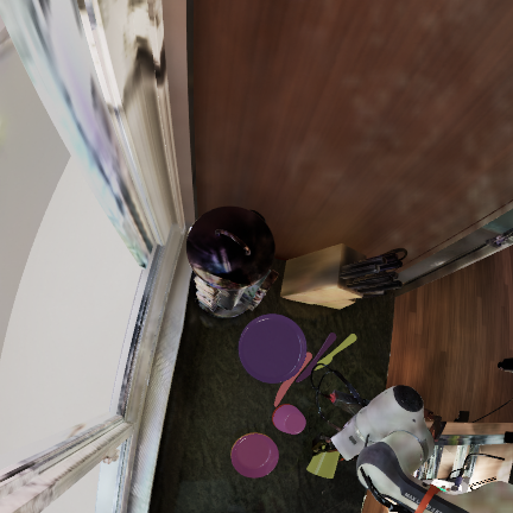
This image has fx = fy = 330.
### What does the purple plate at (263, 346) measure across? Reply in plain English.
Somewhere near 185 mm.

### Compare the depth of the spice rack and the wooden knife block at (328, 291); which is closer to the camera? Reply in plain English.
The spice rack is closer to the camera.

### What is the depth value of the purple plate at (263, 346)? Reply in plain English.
About 890 mm from the camera.

